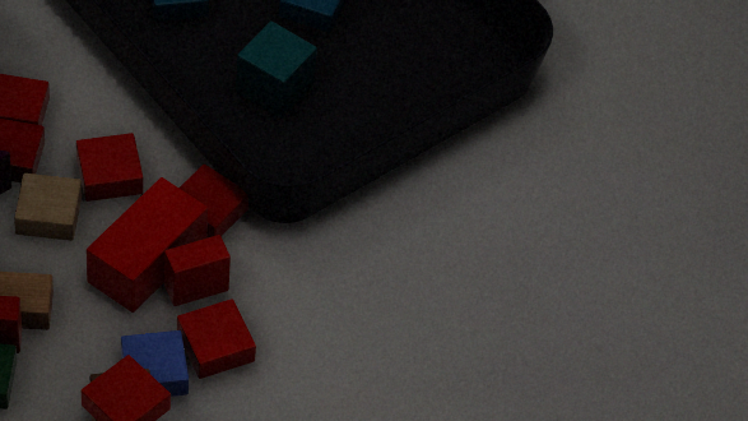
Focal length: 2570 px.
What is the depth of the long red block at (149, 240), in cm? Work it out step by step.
Actual span ≈ 6.4 cm
Opposite edges: (100, 290), (193, 197)
Apparent span = √((193 - 100)² + (290 - 197)²) = 132 px
Depth = focal length × actual span / apparent span = 2570 × 6.4 / 132 = 124.6 cm
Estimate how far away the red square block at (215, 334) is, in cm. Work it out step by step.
Actual span ≈ 3.3 cm
Opposite edges: (206, 306), (227, 369)
Apparent span = √((227 - 206)² + (369 - 306)²) = 66 px
Depth = focal length × actual span / apparent span = 2570 × 3.3 / 66 = 128.5 cm
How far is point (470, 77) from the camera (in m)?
1.34
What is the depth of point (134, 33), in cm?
135.1
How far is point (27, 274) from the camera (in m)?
1.25
